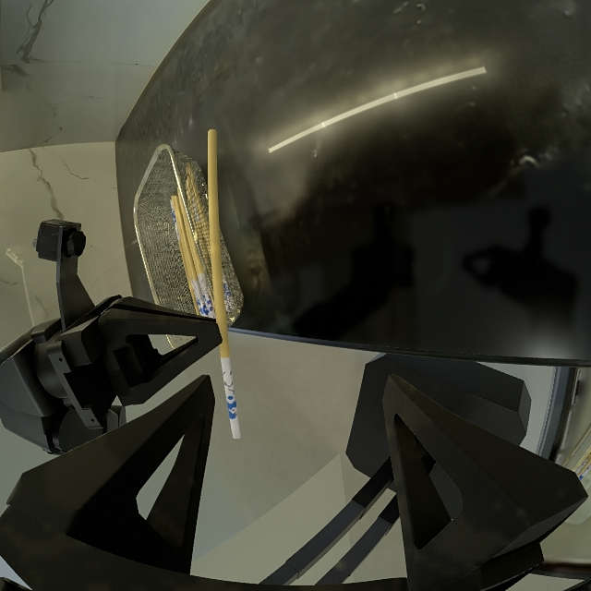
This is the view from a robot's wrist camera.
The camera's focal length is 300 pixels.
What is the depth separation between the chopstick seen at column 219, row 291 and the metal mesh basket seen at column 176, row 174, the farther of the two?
The metal mesh basket seen at column 176, row 174 is more remote from the camera than the chopstick seen at column 219, row 291 by 148 millimetres.
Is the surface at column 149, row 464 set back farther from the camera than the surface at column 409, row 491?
no
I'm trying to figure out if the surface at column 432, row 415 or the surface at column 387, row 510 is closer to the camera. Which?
Out of the surface at column 432, row 415 and the surface at column 387, row 510, closest to the camera is the surface at column 432, row 415.
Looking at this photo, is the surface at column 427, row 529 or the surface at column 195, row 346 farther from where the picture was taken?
From the camera's viewpoint, the farther of the surface at column 427, row 529 and the surface at column 195, row 346 is the surface at column 195, row 346.
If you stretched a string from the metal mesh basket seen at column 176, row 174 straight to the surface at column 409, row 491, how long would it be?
The distance of the metal mesh basket seen at column 176, row 174 from the surface at column 409, row 491 is about 383 millimetres.
